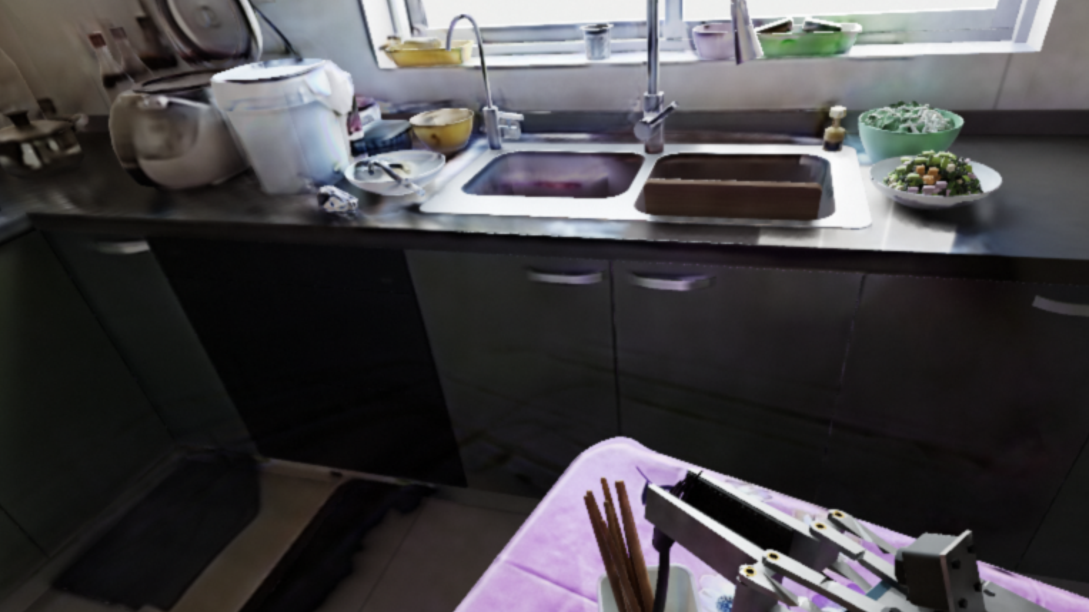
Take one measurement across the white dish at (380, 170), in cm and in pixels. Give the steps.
Actual size ≈ 20.5 cm
Edge pixels: (344, 173), (439, 173)
Size in the image = 439 - 344 = 95 px
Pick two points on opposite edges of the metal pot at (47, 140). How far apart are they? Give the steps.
Actual size ≈ 16.7 cm
Edge pixels: (19, 178), (24, 110)
Size in the image = √((24 - 19)² + (178 - 110)²) = 68 px
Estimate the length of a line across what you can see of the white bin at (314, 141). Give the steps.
Actual size ≈ 30.9 cm
Edge pixels: (276, 60), (309, 193)
Size in the image = √((309 - 276)² + (193 - 60)²) = 137 px
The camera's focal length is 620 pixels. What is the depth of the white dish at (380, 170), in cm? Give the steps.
Distance from the camera = focal length × actual size / size in the image = 620 × 20.5 / 95 = 133.8 cm
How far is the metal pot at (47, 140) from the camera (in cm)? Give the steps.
Distance from the camera = focal length × actual size / size in the image = 620 × 16.7 / 68 = 152.3 cm
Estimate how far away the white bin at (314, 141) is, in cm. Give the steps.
Distance from the camera = focal length × actual size / size in the image = 620 × 30.9 / 137 = 139.8 cm
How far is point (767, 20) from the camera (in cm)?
143.2
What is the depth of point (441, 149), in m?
1.492
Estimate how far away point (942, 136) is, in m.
1.138
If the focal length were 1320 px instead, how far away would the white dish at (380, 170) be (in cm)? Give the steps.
Distance from the camera = focal length × actual size / size in the image = 1320 × 20.5 / 95 = 284.8 cm
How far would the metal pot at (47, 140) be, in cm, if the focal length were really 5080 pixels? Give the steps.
Distance from the camera = focal length × actual size / size in the image = 5080 × 16.7 / 68 = 1247.6 cm
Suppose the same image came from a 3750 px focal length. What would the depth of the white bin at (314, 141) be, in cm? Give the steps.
Distance from the camera = focal length × actual size / size in the image = 3750 × 30.9 / 137 = 845.8 cm
